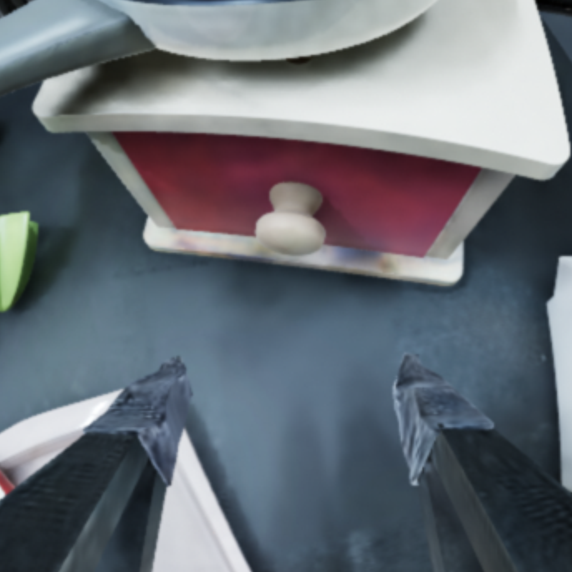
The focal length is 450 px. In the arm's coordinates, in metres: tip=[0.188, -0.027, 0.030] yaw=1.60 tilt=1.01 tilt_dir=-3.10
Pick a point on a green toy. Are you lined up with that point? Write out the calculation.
Green toy: at (10, 251)
Spot straight below the gripper: (298, 390)
Offset right in the picture: about -0.137 m
Offset up in the picture: about 0.059 m
Picture right, in the arm's axes = (cos(yaw), sin(yaw)) = (cos(1.60), sin(1.60)) = (-0.029, 1.000)
Picture up, in the arm's axes = (-sin(yaw), cos(yaw)) = (-1.000, -0.029)
Move = offset right * picture right + offset up * picture up = -0.137 * (-0.029, 1.000) + 0.059 * (-1.000, -0.029) = (-0.055, -0.139) m
Goal = tip + move = (0.188, -0.027) + (-0.055, -0.139) = (0.133, -0.166) m
Length of the move = sqrt((-0.055)^2 + (-0.139)^2) = 0.149 m
Lined up (within 0.02 m)? 0.149 >= 0.02, so no
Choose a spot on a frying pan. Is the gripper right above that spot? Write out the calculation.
Frying pan: at (49, 45)
Spot straight below the gripper: (298, 390)
Offset right in the picture: about -0.051 m
Offset up in the picture: about 0.061 m
Picture right, in the arm's axes = (cos(yaw), sin(yaw)) = (cos(1.60), sin(1.60)) = (-0.029, 1.000)
Picture up, in the arm's axes = (-sin(yaw), cos(yaw)) = (-1.000, -0.029)
Move = offset right * picture right + offset up * picture up = -0.051 * (-0.029, 1.000) + 0.061 * (-1.000, -0.029) = (-0.060, -0.053) m
Goal = tip + move = (0.188, -0.027) + (-0.060, -0.053) = (0.128, -0.080) m
Length of the move = sqrt((-0.060)^2 + (-0.053)^2) = 0.080 m
Lined up (within 0.02 m)? 0.080 >= 0.02, so no
